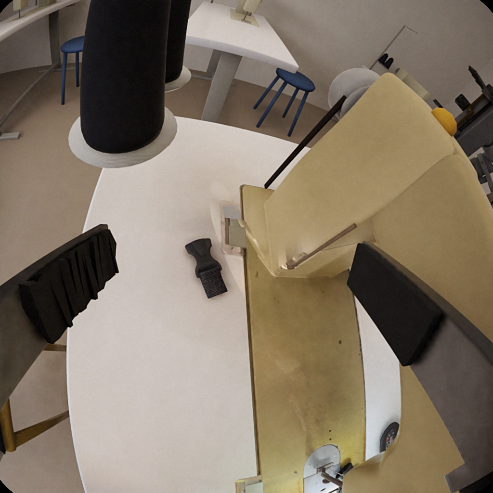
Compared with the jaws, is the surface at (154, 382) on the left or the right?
left

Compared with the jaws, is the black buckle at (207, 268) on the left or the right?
left

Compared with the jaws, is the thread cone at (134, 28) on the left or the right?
left

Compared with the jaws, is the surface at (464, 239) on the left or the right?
right

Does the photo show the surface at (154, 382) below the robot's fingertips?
yes

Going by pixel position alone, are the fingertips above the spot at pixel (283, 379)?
yes

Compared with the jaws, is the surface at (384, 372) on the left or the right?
right

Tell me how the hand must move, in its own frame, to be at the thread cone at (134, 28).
left by 5 cm, up by 11 cm, forward by 2 cm

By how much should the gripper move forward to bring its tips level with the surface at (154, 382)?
6 cm

